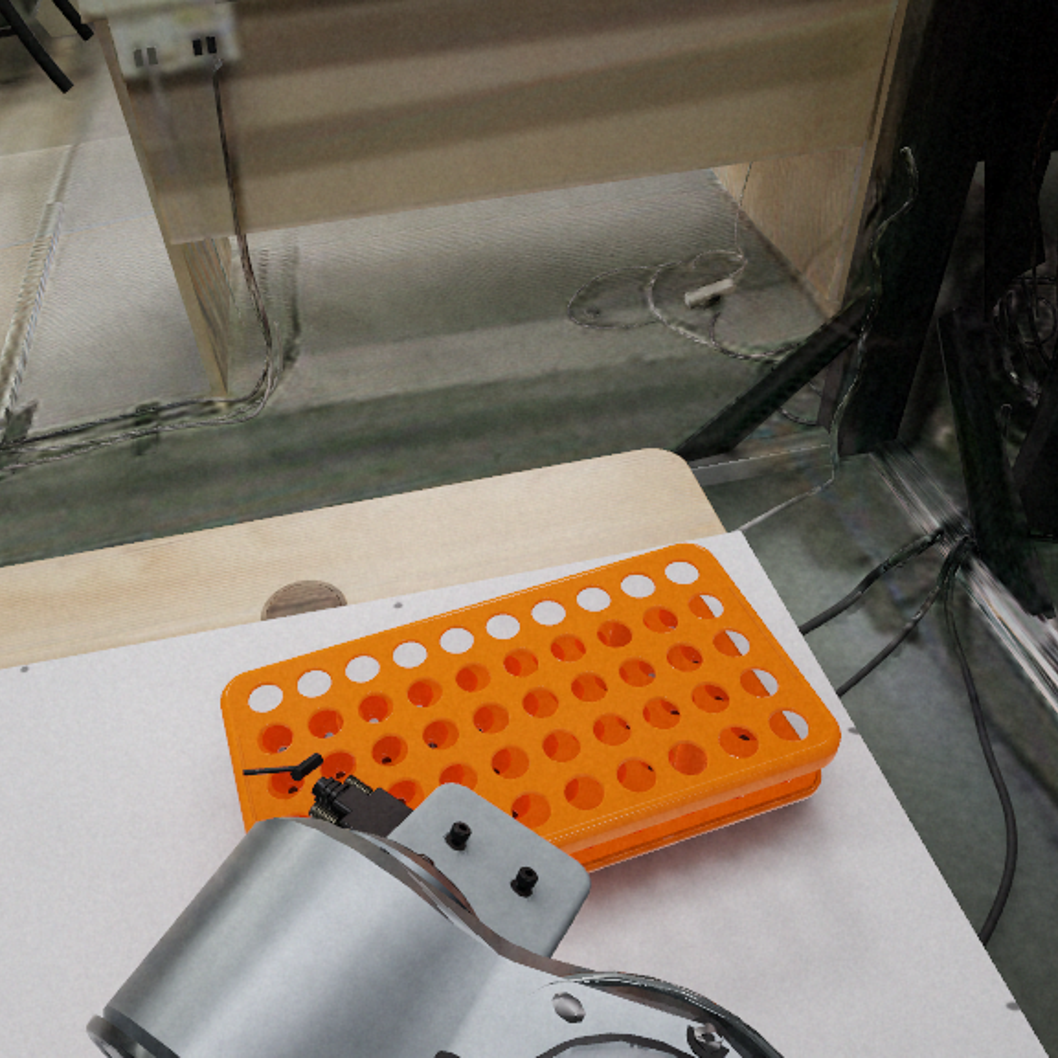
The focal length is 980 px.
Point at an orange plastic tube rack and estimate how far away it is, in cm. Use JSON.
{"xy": [535, 720], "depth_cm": 40.7}
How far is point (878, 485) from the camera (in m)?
1.510
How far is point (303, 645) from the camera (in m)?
0.513
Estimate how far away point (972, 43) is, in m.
1.113
